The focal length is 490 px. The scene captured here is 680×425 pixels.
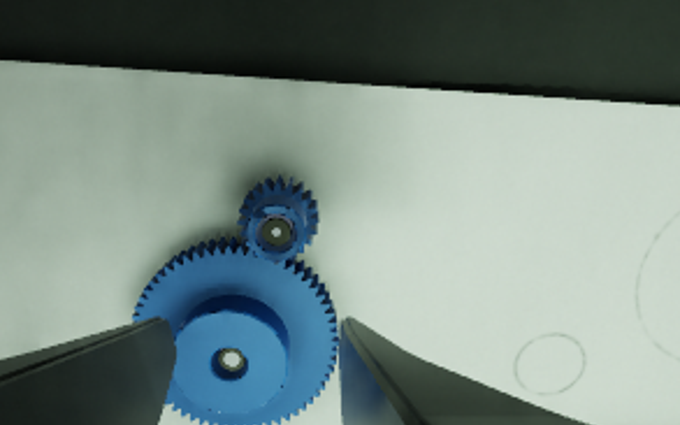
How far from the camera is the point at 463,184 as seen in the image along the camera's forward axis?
0.146m

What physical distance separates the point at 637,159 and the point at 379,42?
0.266 feet

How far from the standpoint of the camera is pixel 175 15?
135 mm

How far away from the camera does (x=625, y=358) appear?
0.164 meters

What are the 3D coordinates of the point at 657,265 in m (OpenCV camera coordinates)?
(0.097, 0.016, 0.156)

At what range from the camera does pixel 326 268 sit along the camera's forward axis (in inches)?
5.92

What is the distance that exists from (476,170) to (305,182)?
0.050 m

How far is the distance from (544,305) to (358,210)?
0.067 m

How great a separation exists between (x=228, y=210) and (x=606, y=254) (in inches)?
4.53

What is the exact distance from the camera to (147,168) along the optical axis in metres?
0.139

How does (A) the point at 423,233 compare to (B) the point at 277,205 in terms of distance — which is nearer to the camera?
(B) the point at 277,205

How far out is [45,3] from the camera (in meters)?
0.133

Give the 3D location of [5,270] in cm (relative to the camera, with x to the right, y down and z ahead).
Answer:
(-10.3, 1.8, 14.5)

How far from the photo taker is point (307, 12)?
5.40 inches

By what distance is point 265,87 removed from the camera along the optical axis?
0.135 m

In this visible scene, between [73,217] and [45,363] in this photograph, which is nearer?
[45,363]

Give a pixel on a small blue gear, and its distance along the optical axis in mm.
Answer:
(286, 198), 131 mm
